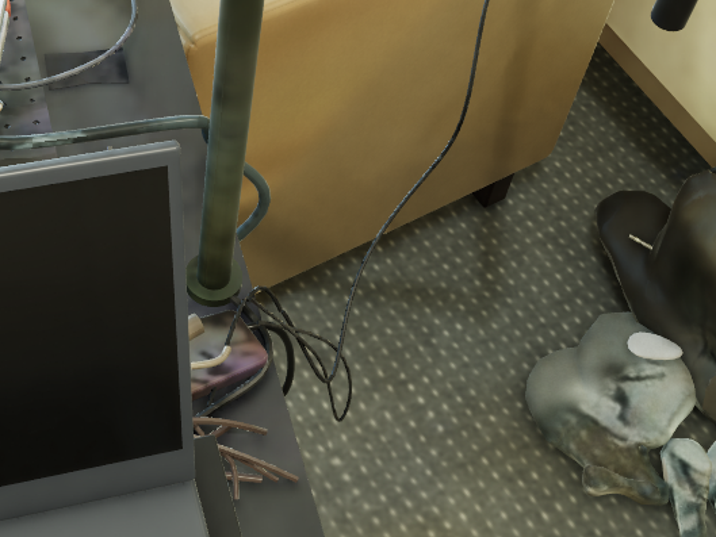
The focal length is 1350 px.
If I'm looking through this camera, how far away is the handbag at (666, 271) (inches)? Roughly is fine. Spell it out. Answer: seventy-six inches
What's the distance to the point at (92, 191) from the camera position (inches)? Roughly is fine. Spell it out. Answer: twenty-eight inches
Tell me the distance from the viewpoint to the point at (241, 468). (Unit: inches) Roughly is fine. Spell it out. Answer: forty-one inches
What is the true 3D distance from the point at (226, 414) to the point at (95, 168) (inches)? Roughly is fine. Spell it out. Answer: fifteen inches
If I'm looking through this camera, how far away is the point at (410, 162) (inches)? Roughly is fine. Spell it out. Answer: seventy inches
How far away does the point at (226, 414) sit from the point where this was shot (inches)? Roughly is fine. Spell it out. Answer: forty-one inches
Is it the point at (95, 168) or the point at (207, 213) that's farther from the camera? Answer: the point at (207, 213)
